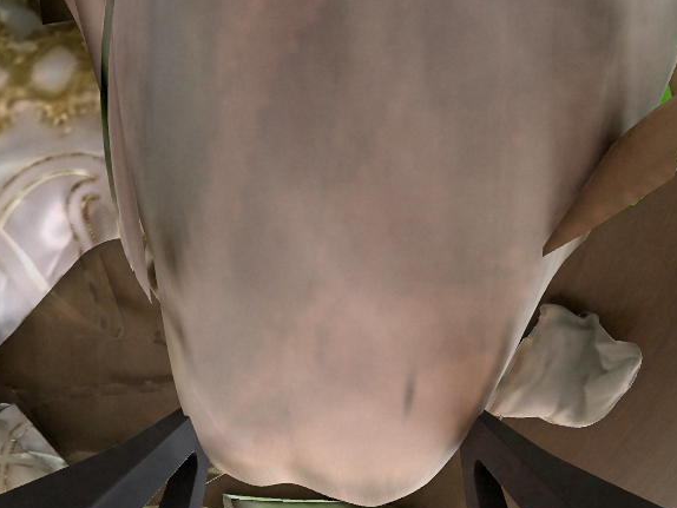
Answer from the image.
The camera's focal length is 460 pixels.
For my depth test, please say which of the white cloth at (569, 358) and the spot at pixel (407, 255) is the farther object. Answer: the white cloth at (569, 358)
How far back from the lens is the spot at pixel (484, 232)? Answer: roughly 2.6 inches
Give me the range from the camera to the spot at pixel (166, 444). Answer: roughly 3.2 inches
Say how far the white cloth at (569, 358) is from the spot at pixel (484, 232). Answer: roughly 6.8 inches
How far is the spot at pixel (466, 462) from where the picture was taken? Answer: roughly 4.1 inches
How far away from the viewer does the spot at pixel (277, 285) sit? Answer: roughly 2.7 inches
